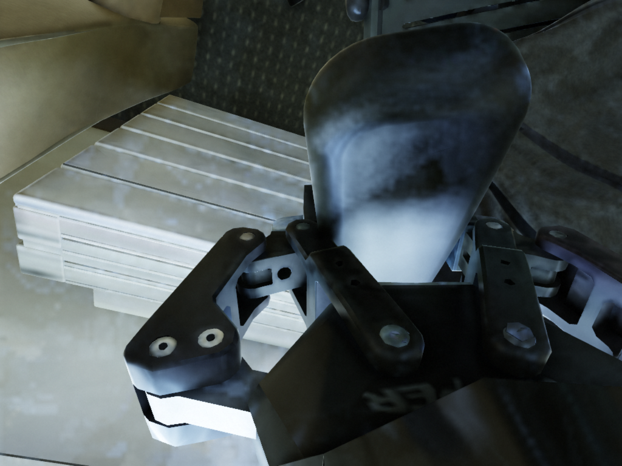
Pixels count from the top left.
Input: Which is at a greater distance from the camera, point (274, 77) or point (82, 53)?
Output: point (274, 77)
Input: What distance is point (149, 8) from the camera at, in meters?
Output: 0.459
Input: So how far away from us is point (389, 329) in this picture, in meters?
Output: 0.077
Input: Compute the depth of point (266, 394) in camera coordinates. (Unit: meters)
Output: 0.072
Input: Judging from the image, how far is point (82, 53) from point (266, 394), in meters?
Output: 0.386
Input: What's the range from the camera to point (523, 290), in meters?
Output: 0.088
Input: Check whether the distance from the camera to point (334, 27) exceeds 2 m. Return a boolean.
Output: false
